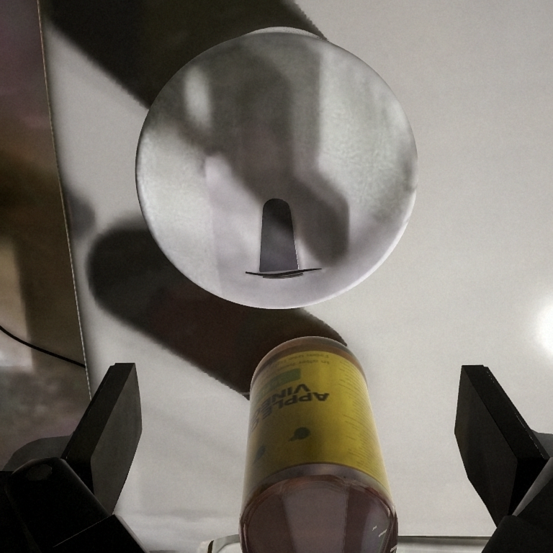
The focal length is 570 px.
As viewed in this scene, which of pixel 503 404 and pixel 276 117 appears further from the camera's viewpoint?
pixel 276 117

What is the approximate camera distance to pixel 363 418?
287 millimetres

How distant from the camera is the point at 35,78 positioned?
3.798ft

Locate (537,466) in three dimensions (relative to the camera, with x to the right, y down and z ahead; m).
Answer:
(0.052, 0.038, 0.115)

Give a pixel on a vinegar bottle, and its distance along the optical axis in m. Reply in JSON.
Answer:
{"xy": [298, 392], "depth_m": 0.292}

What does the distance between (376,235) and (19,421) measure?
61.36 inches

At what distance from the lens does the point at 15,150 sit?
1.217 meters

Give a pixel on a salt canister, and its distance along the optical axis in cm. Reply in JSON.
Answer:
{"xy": [226, 186], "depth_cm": 17.3}

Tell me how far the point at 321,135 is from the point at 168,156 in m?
0.045

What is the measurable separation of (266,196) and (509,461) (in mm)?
98

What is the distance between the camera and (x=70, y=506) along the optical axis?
3.92 inches

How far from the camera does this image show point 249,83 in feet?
0.529

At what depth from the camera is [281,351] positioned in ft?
1.094

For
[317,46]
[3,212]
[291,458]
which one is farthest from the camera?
[3,212]

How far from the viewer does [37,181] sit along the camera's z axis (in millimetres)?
1244

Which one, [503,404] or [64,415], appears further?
[64,415]

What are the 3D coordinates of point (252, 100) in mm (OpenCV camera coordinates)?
(-7, -50, 163)

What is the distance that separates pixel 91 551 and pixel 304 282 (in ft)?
0.373

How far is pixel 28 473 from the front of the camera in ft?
0.350
